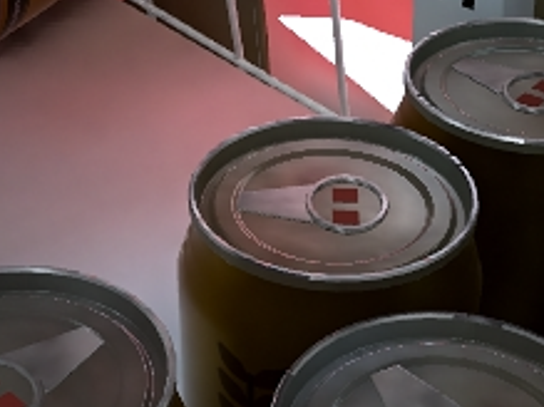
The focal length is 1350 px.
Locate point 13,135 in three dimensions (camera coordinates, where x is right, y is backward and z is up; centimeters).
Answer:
(-9.0, -47.2, 2.4)

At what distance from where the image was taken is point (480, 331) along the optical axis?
0.813 feet

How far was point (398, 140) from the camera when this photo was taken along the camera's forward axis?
30.3 cm

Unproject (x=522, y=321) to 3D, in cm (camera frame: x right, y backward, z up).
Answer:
(6.0, -32.4, -2.8)

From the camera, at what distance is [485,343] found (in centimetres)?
24.8

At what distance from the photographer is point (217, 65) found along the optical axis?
20.26 inches

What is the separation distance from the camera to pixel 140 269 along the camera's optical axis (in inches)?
16.13

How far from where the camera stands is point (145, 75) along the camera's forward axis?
1.665ft

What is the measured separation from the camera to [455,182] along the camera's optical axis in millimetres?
291

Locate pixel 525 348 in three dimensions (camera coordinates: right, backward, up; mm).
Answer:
(46, -245, -26)

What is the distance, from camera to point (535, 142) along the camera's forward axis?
0.299 m

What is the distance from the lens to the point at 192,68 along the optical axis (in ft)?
1.682
